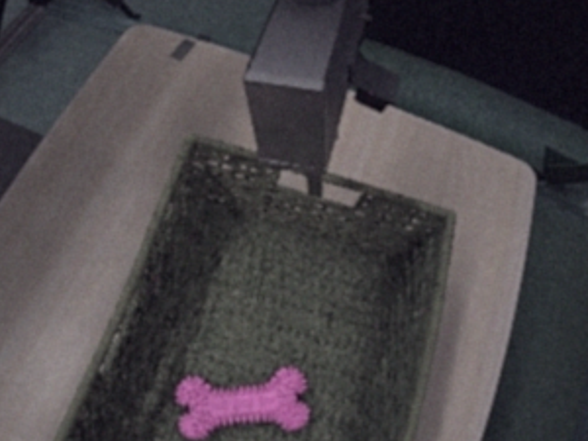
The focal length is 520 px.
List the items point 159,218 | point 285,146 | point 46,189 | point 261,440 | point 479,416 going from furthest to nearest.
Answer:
point 46,189 > point 479,416 > point 261,440 > point 159,218 > point 285,146

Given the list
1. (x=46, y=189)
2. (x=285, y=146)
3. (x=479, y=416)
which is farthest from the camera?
(x=46, y=189)

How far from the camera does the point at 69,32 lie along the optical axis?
146.1cm

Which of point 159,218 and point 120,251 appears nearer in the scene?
point 159,218

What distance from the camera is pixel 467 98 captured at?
1506mm

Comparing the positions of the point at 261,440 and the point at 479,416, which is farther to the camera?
the point at 479,416

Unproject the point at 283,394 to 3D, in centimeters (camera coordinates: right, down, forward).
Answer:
(-0.7, 15.8, 45.4)

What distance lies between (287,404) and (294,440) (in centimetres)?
4.6

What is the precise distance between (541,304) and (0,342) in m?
1.227

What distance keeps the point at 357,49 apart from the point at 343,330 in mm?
289

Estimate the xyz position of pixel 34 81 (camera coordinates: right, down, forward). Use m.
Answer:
(-0.762, -0.414, 1.364)

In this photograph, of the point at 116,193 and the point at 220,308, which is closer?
the point at 220,308

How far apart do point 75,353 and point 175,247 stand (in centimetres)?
15.2

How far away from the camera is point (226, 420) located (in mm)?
446

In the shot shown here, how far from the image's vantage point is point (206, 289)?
0.520 meters

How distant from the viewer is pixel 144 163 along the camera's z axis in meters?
0.583

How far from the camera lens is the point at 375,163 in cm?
61.8

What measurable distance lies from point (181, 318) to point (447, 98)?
4.057 ft

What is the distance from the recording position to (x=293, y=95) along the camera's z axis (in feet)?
0.842

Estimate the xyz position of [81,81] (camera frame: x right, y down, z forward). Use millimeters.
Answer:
(-610, -406, 1379)

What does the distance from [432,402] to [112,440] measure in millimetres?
317

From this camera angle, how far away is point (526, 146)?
1458mm

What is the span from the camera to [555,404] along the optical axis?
1133mm
